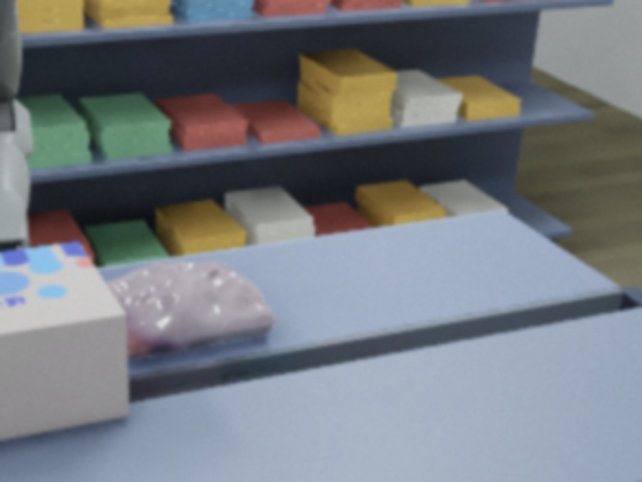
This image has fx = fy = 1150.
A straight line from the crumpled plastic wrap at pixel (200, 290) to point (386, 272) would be 0.33 meters long.
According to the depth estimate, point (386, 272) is 1.59 meters from the camera.
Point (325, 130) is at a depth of 3.12 meters.
